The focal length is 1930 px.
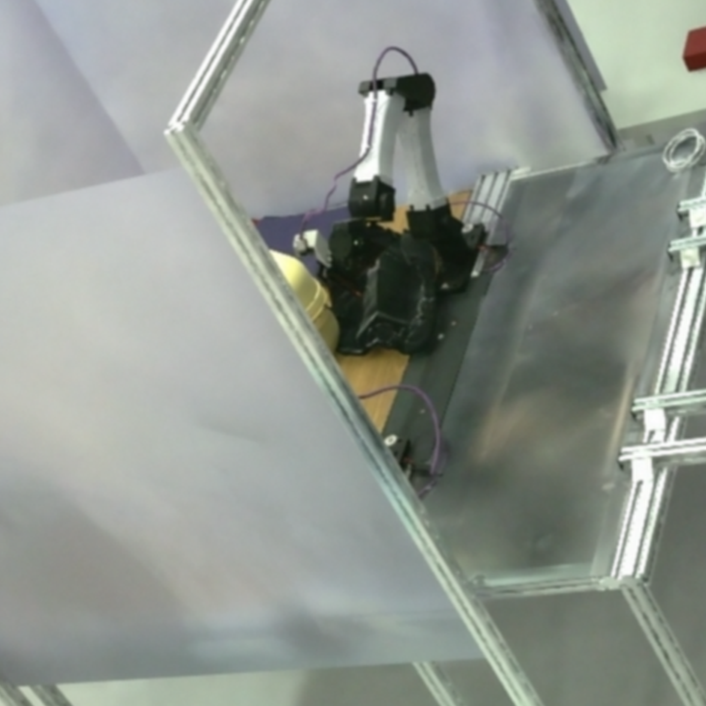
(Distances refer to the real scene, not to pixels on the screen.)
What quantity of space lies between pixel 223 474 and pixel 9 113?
1.251 m

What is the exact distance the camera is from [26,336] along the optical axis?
2966mm

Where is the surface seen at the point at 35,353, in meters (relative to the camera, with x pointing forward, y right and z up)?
(2.988, -0.493, 0.000)

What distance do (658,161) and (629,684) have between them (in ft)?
3.437

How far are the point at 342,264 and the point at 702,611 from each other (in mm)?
1051

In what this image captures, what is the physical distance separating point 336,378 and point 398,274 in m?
1.100

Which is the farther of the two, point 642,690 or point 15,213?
point 642,690

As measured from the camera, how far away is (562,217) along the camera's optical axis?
3.821m

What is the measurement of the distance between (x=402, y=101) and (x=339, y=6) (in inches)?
14.09

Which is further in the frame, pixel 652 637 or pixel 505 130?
pixel 505 130

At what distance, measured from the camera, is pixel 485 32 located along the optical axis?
12.654 ft

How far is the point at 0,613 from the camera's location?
3.545 meters

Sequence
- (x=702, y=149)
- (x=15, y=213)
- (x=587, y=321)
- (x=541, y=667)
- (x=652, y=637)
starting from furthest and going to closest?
(x=541, y=667) > (x=702, y=149) > (x=587, y=321) > (x=652, y=637) > (x=15, y=213)

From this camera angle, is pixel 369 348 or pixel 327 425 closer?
pixel 327 425

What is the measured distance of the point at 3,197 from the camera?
12.880 feet

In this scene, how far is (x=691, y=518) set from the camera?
4.143 metres

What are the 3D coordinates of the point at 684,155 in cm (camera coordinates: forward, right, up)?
(378.9, 65.2, 38.8)

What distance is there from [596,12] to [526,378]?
1.231m

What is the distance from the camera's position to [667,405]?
321.7 cm

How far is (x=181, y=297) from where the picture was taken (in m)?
2.798

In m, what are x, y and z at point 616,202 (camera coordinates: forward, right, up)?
(3.775, 0.517, 0.295)

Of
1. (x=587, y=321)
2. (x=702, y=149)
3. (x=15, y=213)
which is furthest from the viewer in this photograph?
(x=702, y=149)

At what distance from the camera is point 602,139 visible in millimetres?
3918
